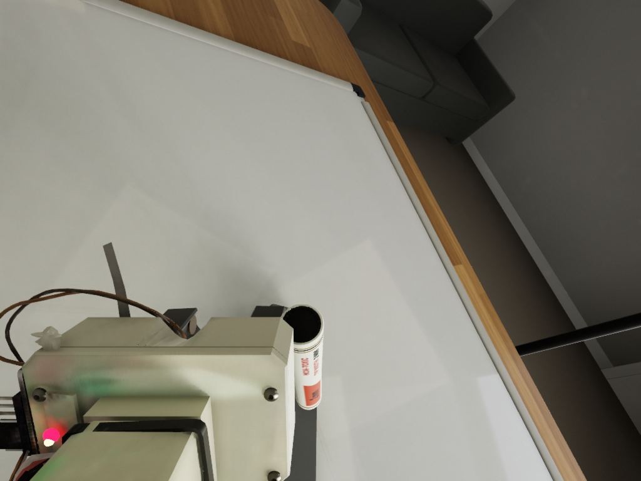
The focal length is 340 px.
What's the distance to the point at column 222, row 124 from the camera position?
40.1 cm

What distance is the point at column 122, row 248 from the camera at?
26.8 cm

hey which is further back, the point at column 129, row 220 or the point at column 290, row 439
the point at column 129, row 220

how far away is the point at column 87, row 382 from the camera in this shot
9.4 cm

Work out how far the point at column 422, row 332 is from the camera's viewpoint.
42.1 cm

Give me the range from the camera to the point at column 19, row 310.
11.5 cm

